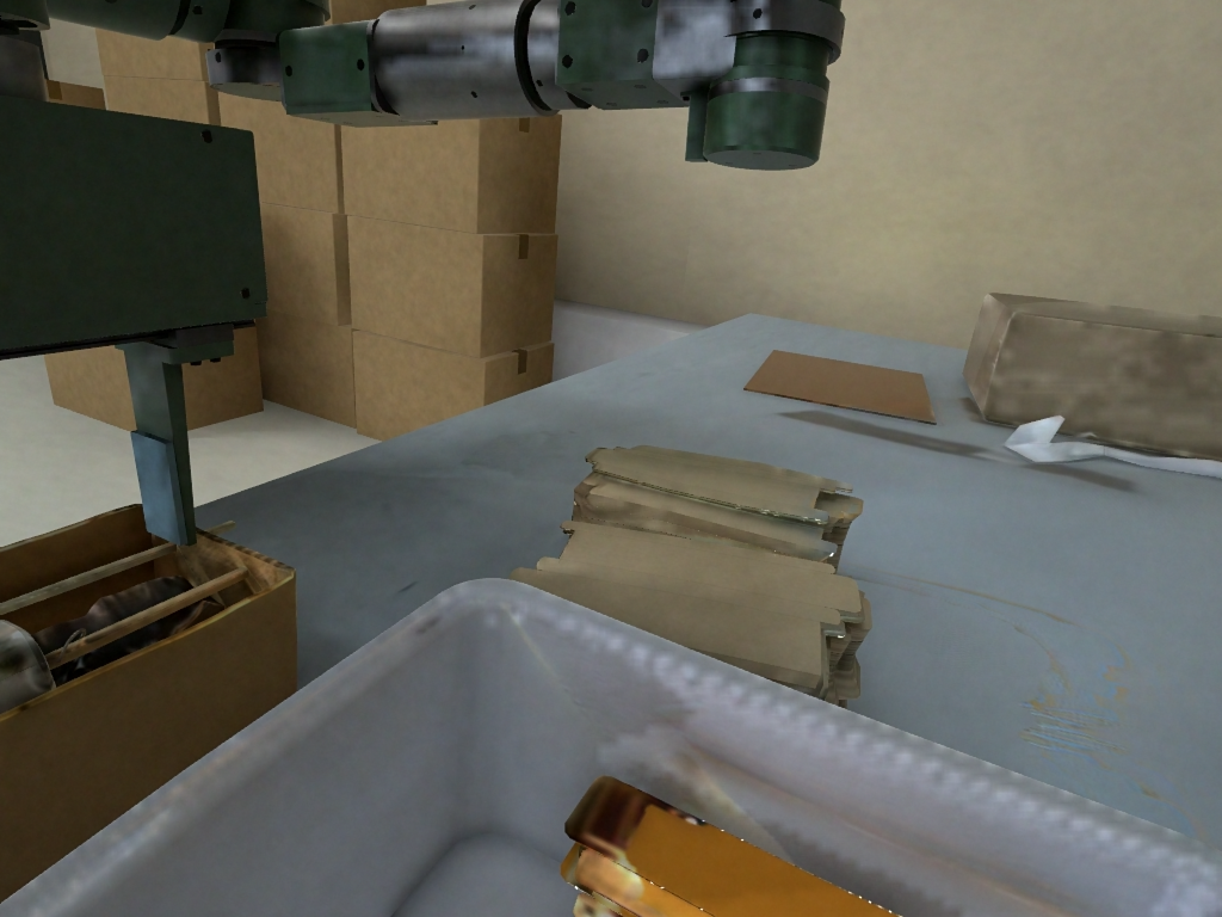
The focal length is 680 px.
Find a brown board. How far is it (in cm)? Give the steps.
Position in the image: (886, 400)
Opposite edges: (759, 368), (929, 399)
Apparent size = sqrt((929 - 759)^2 + (399 - 368)^2) = 173 px
True size ≈ 23.9 cm
Depth = focal length * true size / apparent size = 680 * 23.9 / 173 = 93.9 cm
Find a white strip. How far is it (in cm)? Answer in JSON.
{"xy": [1030, 439], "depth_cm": 78.7}
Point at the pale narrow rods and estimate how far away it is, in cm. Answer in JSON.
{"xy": [105, 571], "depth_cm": 28.3}
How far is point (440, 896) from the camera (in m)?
0.230
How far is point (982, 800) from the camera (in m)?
0.179
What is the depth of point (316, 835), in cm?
18.4
